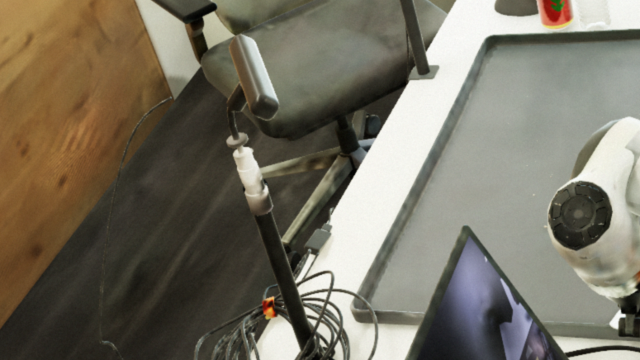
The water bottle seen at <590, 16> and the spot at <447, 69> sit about 1.0 ft from each other.
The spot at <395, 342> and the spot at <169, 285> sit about 5.4 ft from each other.
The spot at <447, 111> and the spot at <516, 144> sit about 0.6 ft from each other.
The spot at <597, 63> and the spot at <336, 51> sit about 3.0 ft from each other.
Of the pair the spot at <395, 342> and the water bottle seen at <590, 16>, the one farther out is the water bottle seen at <590, 16>.
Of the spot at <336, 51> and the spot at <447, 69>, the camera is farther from the spot at <336, 51>.
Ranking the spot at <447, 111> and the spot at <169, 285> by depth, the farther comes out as the spot at <169, 285>.
